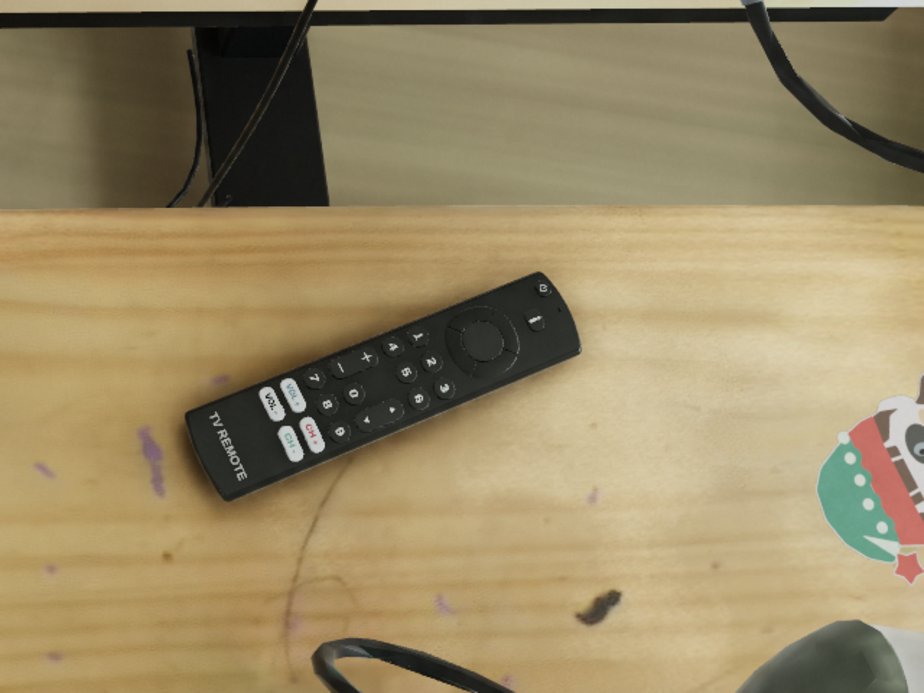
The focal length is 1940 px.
Question: Could you tell me whether the black remote control would fit into a gap 0.77 inches wide?
Answer: no

Question: Need to know how long the black remote control is before moving on.
Answer: 6.2 inches

